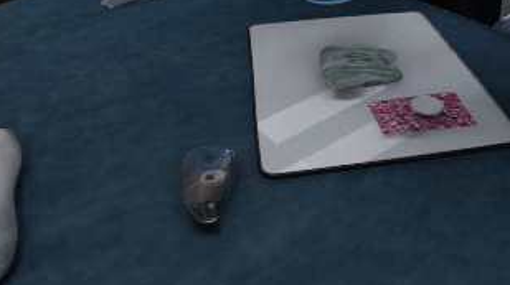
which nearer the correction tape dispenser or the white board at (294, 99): The correction tape dispenser.
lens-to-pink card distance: 43 centimetres.
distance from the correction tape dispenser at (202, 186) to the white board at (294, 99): 15 centimetres.
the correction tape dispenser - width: 4 centimetres.
